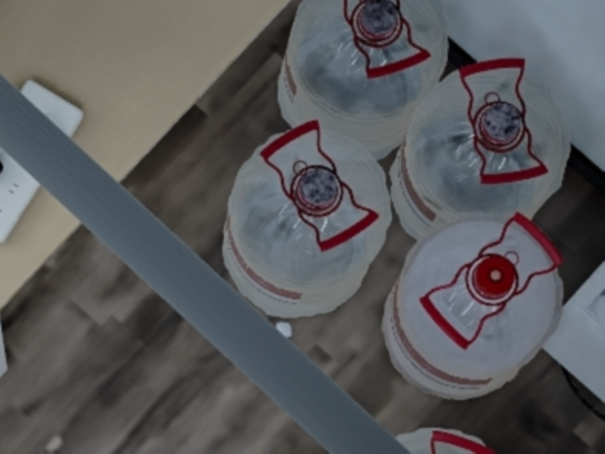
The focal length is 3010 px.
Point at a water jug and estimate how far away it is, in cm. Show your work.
Position in the image: (451, 292)
Edges: (414, 245), (529, 361)
Size in pixels = √((529 - 414)² + (361 - 245)²) = 163 px
Actual size ≈ 26.2 cm
Distance from the camera = focal length · actual size / size in pixels = 3010 · 26.2 / 163 = 483.8 cm
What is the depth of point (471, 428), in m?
5.218
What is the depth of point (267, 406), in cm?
522.2
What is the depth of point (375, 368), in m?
5.239
